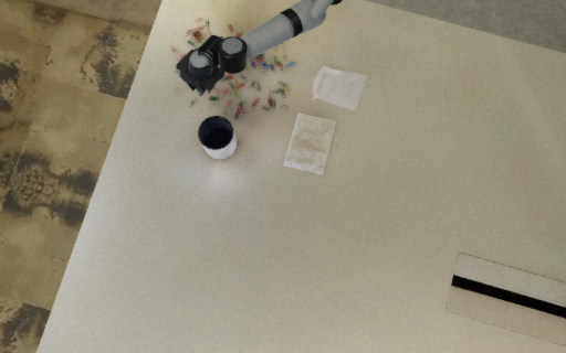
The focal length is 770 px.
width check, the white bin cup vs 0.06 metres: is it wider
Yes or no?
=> yes
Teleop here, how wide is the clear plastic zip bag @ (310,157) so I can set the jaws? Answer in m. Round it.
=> 0.1 metres
